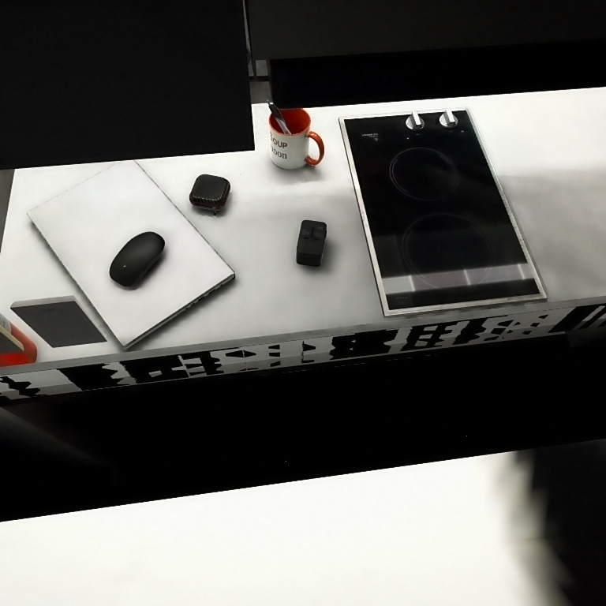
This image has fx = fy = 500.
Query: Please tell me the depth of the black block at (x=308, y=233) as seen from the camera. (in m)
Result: 0.920 m
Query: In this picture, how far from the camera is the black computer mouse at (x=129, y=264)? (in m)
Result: 0.871 m
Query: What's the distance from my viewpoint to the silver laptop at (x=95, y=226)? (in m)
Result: 0.940 m
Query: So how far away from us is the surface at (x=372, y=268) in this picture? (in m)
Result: 0.936 m
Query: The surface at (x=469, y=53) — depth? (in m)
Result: 0.343 m
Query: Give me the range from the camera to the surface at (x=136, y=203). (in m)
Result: 0.966 m
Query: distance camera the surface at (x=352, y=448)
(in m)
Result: 1.637 m
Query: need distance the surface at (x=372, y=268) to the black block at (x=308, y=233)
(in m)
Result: 0.135 m
